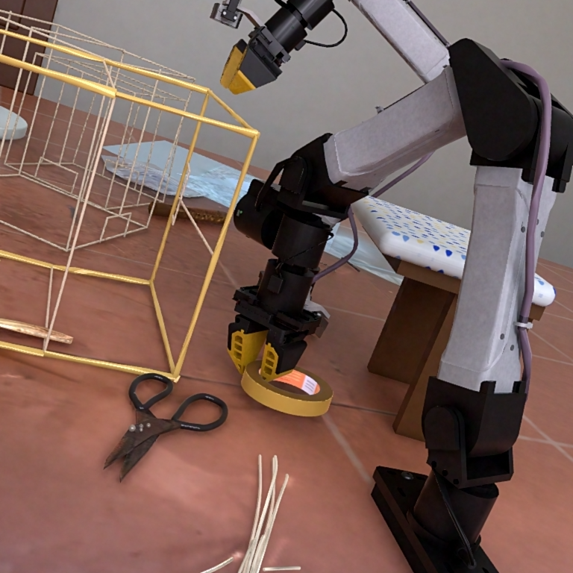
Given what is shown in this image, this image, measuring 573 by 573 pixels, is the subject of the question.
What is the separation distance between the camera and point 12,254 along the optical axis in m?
1.077

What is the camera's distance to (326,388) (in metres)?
0.927

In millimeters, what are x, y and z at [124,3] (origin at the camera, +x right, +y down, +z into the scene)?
(-520, -912, 2512)

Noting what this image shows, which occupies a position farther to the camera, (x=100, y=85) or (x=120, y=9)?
(x=120, y=9)

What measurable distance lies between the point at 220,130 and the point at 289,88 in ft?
0.926

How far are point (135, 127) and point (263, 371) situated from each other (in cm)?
192.0

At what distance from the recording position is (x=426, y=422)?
0.689 m

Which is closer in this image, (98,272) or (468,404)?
(468,404)

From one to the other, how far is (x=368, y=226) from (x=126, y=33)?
1.867m

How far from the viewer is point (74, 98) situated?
2577mm

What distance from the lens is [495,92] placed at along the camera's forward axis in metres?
0.666

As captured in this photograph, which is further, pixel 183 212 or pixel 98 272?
pixel 183 212

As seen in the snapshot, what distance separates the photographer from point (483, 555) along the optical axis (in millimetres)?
708

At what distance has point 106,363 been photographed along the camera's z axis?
0.860 metres

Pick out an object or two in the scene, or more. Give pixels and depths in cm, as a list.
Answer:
- black handled scissors (151, 429): 75.4 cm
- yellow tape roll (297, 406): 87.0 cm

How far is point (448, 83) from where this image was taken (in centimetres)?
72.2

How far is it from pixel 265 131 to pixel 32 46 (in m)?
0.815

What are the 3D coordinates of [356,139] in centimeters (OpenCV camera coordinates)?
(7.2, -15.3, 81.0)
